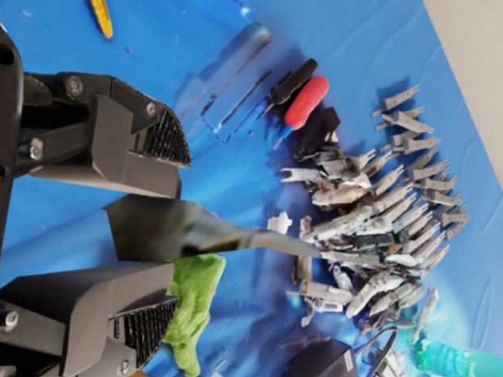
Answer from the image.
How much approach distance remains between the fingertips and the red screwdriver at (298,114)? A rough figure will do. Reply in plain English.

Roughly 23 centimetres.

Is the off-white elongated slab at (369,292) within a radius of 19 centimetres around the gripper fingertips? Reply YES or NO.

NO.

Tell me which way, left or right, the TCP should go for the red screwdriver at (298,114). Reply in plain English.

Should be right.

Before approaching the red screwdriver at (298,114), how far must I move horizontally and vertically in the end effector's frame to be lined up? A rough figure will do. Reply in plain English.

Move 4 centimetres right and 14 centimetres up.

